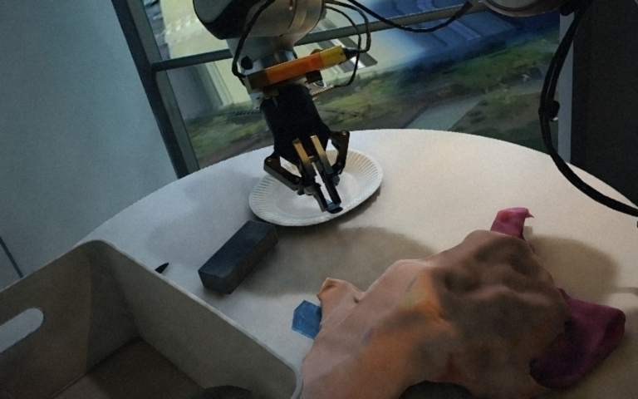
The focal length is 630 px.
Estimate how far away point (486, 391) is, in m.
0.64
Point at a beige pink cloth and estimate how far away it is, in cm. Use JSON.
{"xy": [443, 311], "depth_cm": 62.6}
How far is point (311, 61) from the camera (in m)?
0.82
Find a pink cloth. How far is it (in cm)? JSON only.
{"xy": [586, 347], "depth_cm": 65.6}
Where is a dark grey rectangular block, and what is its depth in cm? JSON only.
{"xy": [264, 235], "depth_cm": 90.5}
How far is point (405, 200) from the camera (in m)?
0.96
